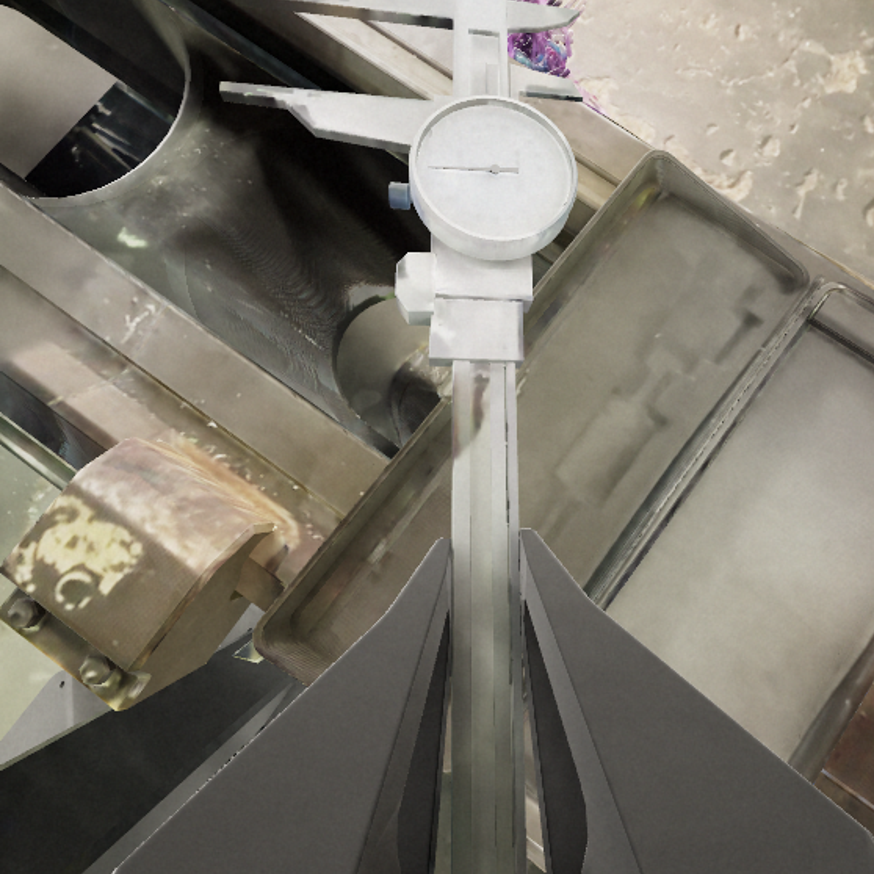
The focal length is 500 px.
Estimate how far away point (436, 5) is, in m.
0.136
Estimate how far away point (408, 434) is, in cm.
72.9
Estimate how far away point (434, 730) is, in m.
0.089
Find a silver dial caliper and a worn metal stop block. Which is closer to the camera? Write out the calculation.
Silver dial caliper: at (478, 173), depth ≈ 11.5 cm
Worn metal stop block: at (163, 556), depth ≈ 21.5 cm
Compare the depths: 11.5 < 21.5
Closer to the camera: silver dial caliper
